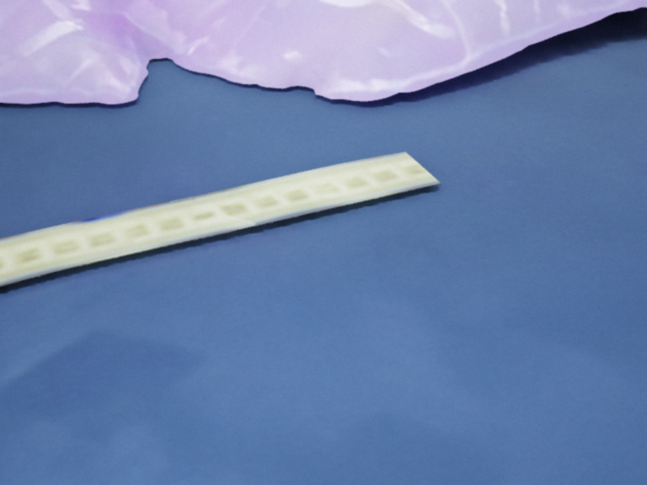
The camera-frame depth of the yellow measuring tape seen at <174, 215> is 28.7 cm.
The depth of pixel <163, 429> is 22.3 cm.
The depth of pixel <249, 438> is 22.2 cm.
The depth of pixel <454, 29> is 36.5 cm.
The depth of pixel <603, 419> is 23.2 cm.
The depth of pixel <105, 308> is 25.6 cm.
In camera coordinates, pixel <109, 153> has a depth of 31.7 cm.
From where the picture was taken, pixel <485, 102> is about 35.8 cm away.
